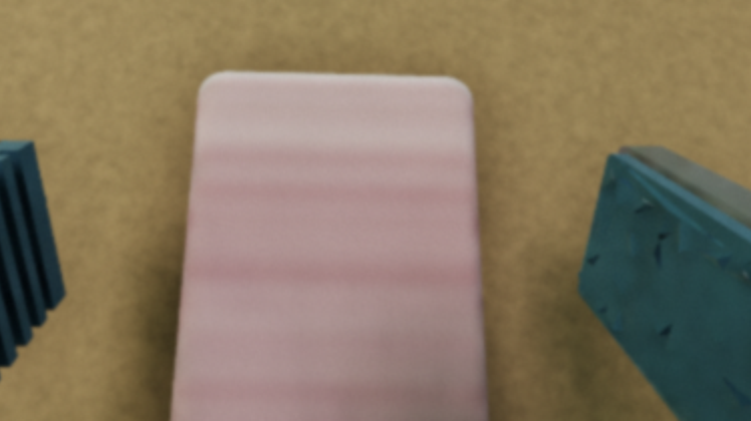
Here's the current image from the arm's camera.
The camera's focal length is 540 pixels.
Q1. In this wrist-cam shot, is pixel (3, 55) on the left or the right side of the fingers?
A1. left

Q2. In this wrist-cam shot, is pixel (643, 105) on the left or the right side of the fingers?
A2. right

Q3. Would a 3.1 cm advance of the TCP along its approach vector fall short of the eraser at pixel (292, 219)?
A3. No.

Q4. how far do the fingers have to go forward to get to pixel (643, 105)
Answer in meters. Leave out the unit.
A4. 0.059

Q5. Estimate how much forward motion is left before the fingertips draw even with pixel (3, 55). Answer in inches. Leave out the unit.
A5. 2.6

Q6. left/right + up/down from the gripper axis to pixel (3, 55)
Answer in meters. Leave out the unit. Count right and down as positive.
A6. (-0.077, -0.014)

